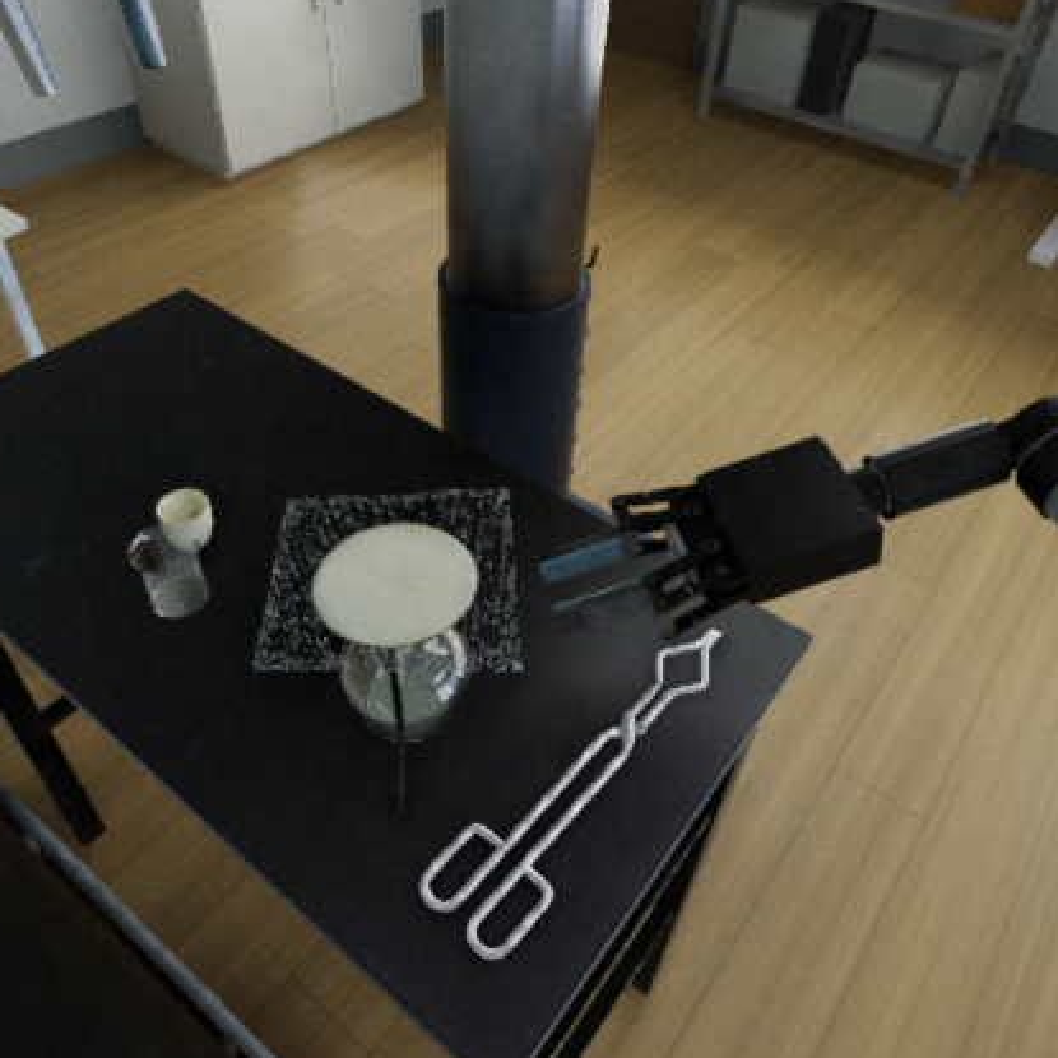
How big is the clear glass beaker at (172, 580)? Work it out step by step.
True span ≈ 7.4 cm
Opposite edges: (158, 525), (181, 616)
Span in the image = √((181 - 158)² + (616 - 525)²) = 94 px
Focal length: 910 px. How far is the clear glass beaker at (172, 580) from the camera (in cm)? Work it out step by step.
Depth = focal length · true span / span in the image = 910 · 7.4 / 94 = 71.6 cm
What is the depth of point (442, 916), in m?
0.563
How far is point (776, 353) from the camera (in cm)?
235.9
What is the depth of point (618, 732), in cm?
64.9
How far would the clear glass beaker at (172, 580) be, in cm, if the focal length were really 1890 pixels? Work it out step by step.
Depth = focal length · true span / span in the image = 1890 · 7.4 / 94 = 148.8 cm
